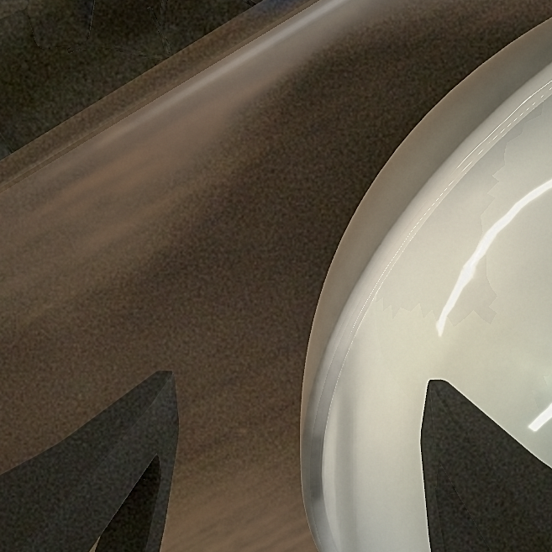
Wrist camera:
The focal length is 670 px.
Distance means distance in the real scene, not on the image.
Operator: What distance is there between the point at x=454, y=510 and the point at x=281, y=248?
Robot: 7.0 centimetres
Operator: What distance is there between the point at x=81, y=264 and the point at x=186, y=417?
Robot: 5.1 centimetres
Operator: What distance is there between the point at x=260, y=44 and the point at x=287, y=55?
Robot: 0.6 centimetres
Operator: What's the camera's distance to the point at x=454, y=510?
Robot: 10.2 centimetres
Operator: Tell me the distance between the camera and the point at x=81, y=264.
Robot: 14.5 centimetres
Operator: The point at x=186, y=417 or the point at x=287, y=55, farther from camera?
Robot: the point at x=186, y=417
Operator: What's the distance to the point at x=281, y=248 from the camera position?
Robot: 15.2 centimetres
Operator: Is the point at x=260, y=44 further away from the camera than the point at x=123, y=286? Write 1 for yes and 0 for no.
Robot: 0
